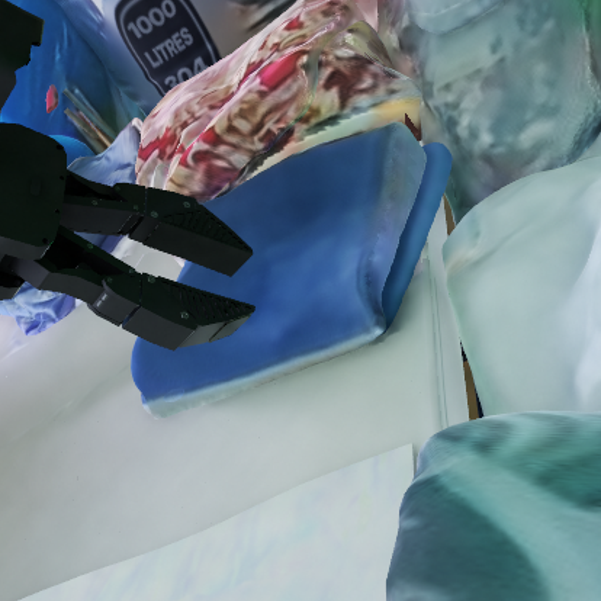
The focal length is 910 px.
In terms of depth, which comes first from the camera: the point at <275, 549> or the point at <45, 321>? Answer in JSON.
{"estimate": "point at <275, 549>"}

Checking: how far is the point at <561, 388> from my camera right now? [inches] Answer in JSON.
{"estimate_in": 19.9}

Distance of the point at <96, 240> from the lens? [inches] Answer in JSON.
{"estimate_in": 40.2}

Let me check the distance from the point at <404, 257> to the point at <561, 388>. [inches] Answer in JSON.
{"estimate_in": 6.0}

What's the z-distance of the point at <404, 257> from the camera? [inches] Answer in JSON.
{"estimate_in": 24.2}

